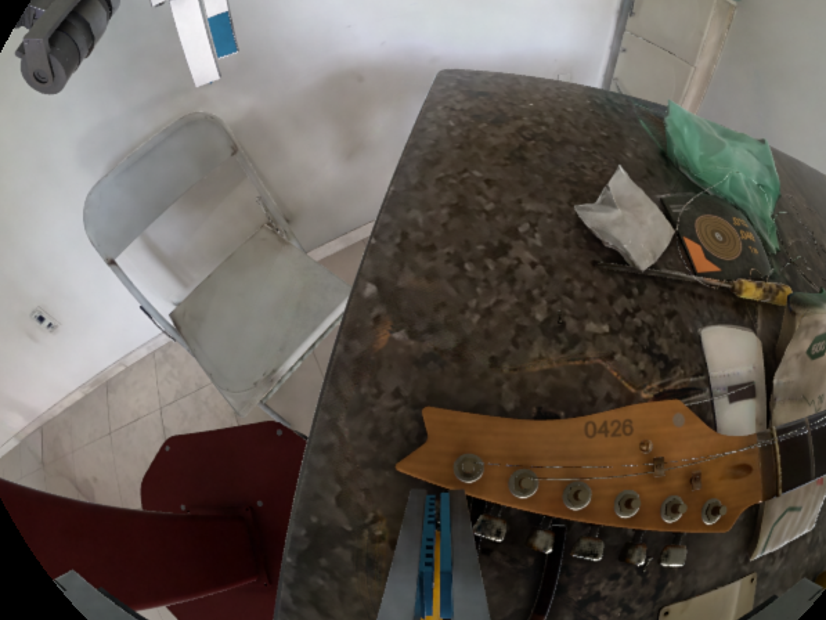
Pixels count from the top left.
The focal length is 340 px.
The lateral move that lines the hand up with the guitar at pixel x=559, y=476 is 0.055 meters to the right.
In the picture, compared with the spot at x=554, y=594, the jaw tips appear higher.
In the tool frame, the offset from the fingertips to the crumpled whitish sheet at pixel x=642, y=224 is 0.170 meters to the right, 0.150 meters up and 0.126 meters forward.
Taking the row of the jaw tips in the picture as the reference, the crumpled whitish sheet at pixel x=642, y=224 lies above it.
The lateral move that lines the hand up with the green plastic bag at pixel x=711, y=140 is 0.312 meters to the right.
